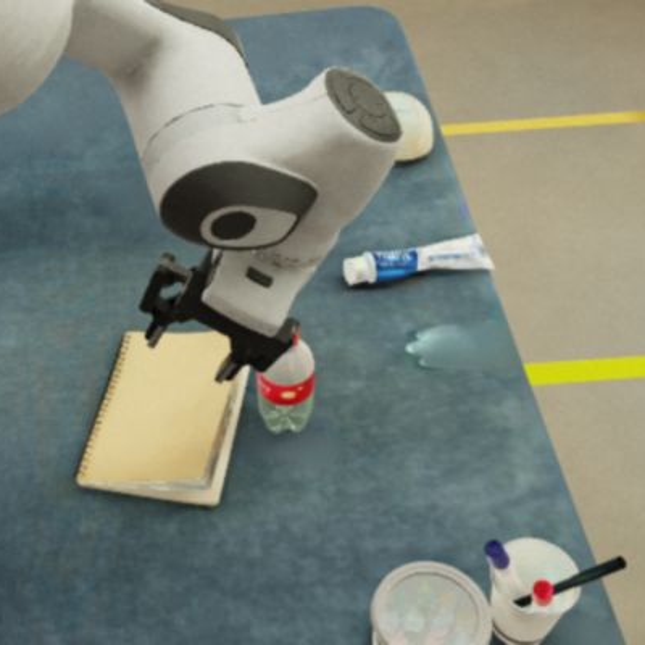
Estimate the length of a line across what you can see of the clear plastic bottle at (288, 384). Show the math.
True span ~ 5.5 cm
Endpoints: (258, 384), (314, 384)
Span in the image = 314 - 258 = 56 px
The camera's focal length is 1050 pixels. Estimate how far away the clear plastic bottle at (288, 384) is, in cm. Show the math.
Depth = focal length * true span / span in the image = 1050 * 5.5 / 56 = 103.1 cm
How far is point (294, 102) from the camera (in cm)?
71.6
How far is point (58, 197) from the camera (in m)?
1.387
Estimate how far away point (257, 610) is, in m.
0.969
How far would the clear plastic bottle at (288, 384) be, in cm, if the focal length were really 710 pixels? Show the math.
Depth = focal length * true span / span in the image = 710 * 5.5 / 56 = 69.7 cm
